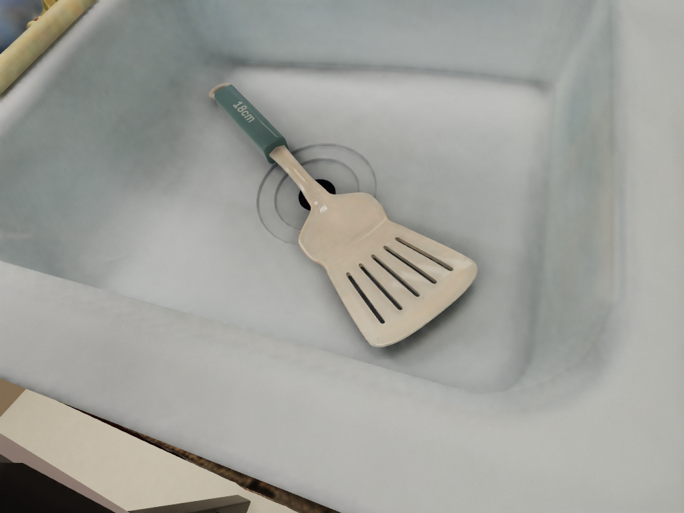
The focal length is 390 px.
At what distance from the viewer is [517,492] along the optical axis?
0.068 meters

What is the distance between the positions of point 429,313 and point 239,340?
0.222ft

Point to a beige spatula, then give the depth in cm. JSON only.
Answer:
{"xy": [354, 237], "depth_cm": 16.6}

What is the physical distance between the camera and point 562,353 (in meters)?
0.099

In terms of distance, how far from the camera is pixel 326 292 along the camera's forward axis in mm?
159

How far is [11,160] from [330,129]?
137 mm

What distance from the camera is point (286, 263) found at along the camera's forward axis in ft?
0.552

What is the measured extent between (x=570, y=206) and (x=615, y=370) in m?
0.068

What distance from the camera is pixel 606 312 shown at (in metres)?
0.085

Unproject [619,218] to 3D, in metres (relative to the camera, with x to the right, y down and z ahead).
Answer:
(0.066, -0.009, 0.092)

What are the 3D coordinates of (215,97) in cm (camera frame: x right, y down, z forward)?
(-6.9, -8.7, 21.2)

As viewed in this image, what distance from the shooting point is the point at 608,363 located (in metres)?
0.076

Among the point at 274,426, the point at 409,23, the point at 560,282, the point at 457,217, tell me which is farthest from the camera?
the point at 409,23

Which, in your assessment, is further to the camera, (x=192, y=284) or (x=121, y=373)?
(x=192, y=284)

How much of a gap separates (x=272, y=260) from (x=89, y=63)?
4.71 inches

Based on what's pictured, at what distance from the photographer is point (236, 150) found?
0.676 feet

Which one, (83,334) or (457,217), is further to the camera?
(457,217)

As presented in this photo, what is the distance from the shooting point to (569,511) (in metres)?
0.065
